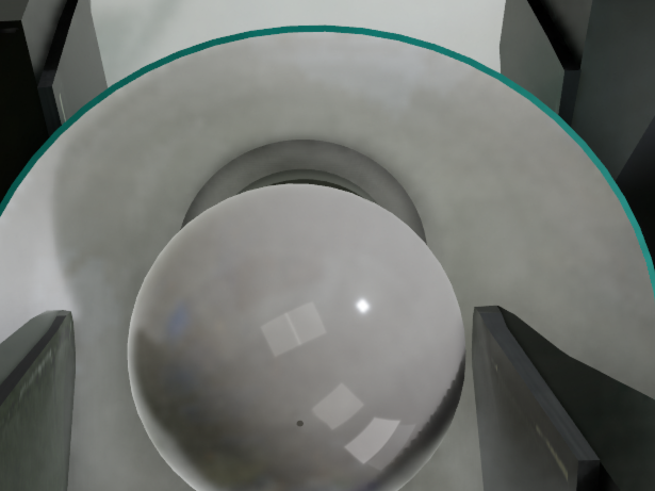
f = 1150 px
If I'm looking through this camera, how far away is the white light bulb at (240, 371)? Measure in cm. Return JSON.
Answer: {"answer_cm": 16.9}
How far is point (156, 239) from where the picture was taken? Measure in cm. Return JSON.
Answer: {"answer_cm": 24.0}
Tell me the distance between the camera and point (431, 357). Measure in cm. Return JSON.
Answer: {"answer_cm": 17.7}
Based on this photo, what's the distance between the white light bulb at (240, 371) and point (136, 355)? Measure in cm. Return JSON.
Answer: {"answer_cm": 2.3}
Where along the depth axis is point (555, 203), counting from the camera? Measure in cm. Return JSON.
Answer: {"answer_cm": 20.5}
Give the 3D distance separating point (555, 203) and point (174, 378). Measure in cm. Return JSON.
Answer: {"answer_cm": 7.6}
